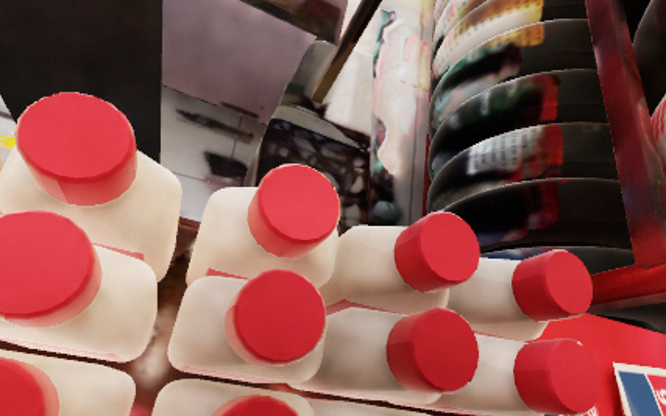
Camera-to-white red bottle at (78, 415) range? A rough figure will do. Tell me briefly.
Maybe 13 cm.

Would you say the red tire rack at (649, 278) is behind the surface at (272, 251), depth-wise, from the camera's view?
Yes

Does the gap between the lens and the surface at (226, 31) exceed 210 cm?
No

